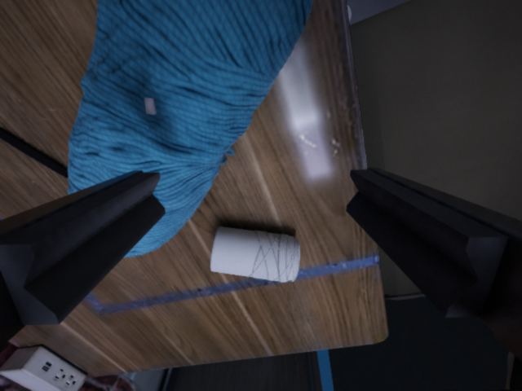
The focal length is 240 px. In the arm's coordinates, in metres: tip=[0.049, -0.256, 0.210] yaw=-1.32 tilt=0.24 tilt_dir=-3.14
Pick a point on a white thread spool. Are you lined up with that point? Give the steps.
White thread spool: pixel (251, 251)
Where the gripper would land: (264, 119)
Error right in the image ≈ -0.012 m
Error up in the image ≈ -0.132 m
Image right, in the arm's axes = (cos(yaw), sin(yaw)) = (cos(-1.32), sin(-1.32)) = (0.248, -0.969)
Image up, in the arm's axes = (-sin(yaw), cos(yaw)) = (0.969, 0.248)
Move = error right × image right + error up × image up = -0.012 × (0.248, -0.969) + (-0.132) × (0.969, 0.248) = (-0.131, -0.021) m
Goal = tip + move = (0.049, -0.256) + (-0.131, -0.021) = (-0.082, -0.277) m
Length of the move = √((-0.131)² + (-0.021)²) = 0.133 m
Lined up (within 0.02 m)? 0.133 ≥ 0.02, so no
